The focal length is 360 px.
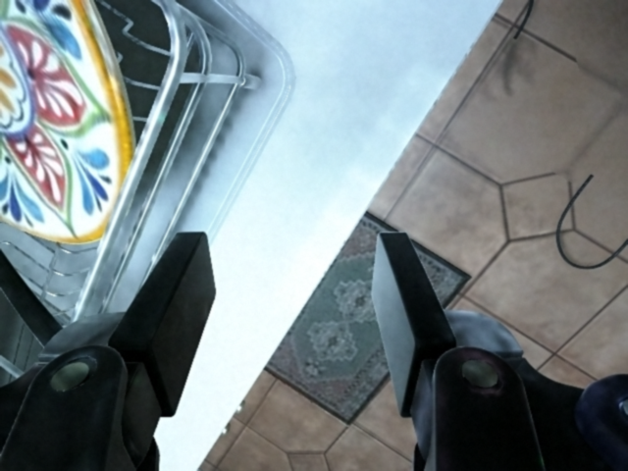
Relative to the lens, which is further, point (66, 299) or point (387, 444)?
point (387, 444)

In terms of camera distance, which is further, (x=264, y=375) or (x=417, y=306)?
(x=264, y=375)

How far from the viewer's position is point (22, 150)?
252 millimetres

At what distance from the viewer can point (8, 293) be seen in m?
0.30

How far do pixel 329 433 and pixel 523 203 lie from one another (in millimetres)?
1227

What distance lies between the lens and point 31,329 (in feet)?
0.97

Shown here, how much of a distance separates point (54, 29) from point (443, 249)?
1206 millimetres

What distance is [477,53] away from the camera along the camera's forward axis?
41.10 inches

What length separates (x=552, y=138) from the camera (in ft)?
3.48

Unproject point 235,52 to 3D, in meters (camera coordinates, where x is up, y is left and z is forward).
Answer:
(0.116, 0.050, 0.231)

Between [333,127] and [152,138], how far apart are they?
0.14m

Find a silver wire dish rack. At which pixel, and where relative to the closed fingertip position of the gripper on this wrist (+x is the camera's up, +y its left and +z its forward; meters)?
(181,41), offset (0.086, 0.047, 0.050)

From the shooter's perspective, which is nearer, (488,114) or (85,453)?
(85,453)

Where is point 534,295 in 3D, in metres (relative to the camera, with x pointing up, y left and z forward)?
(-0.200, -0.729, 1.203)

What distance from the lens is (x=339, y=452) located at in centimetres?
162.1

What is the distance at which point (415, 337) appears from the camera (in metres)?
0.06

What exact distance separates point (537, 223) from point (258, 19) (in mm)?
1154

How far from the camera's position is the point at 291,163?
11.06 inches
